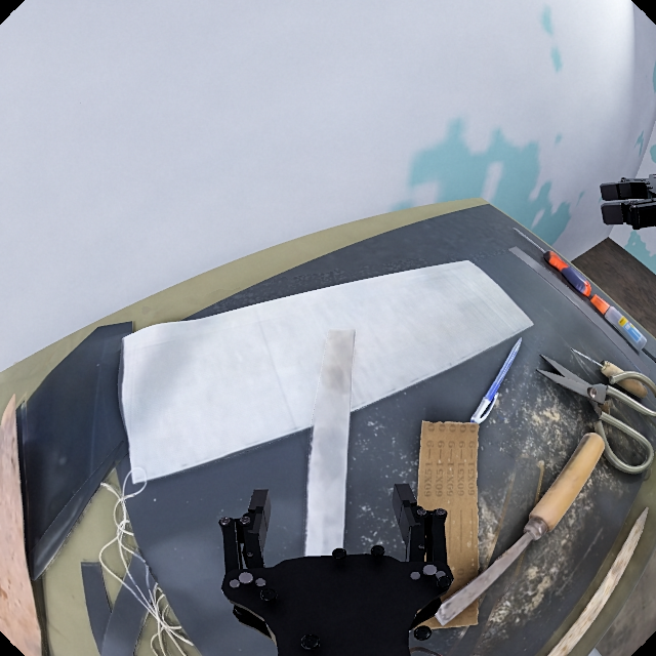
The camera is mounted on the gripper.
Question: The dark grey strap at pixel (x=132, y=615) — depth (inches)?
Answer: about 5.9in

Question: Need depth of point (x=521, y=470) from the camera. Answer in inches.
Answer: about 9.8in

Question: depth of the wood handled chisel at pixel (x=590, y=455)
Answer in inches.
Answer: about 8.5in

Question: Checking: how far is the scissors at pixel (x=565, y=380) from my camera right now (inches)?
Answer: about 11.4in

Question: Can you see whether the long grey strip at pixel (x=335, y=434) or the white fabric sheet at pixel (x=255, y=364) is farther from the camera?
Answer: the white fabric sheet

Question: Guess how far point (x=285, y=501) is from the lens. Answer in inches.
Answer: about 9.6in

Question: Which sits in front relative to the camera, point (x=60, y=501) or point (x=322, y=563)?
Answer: point (x=322, y=563)

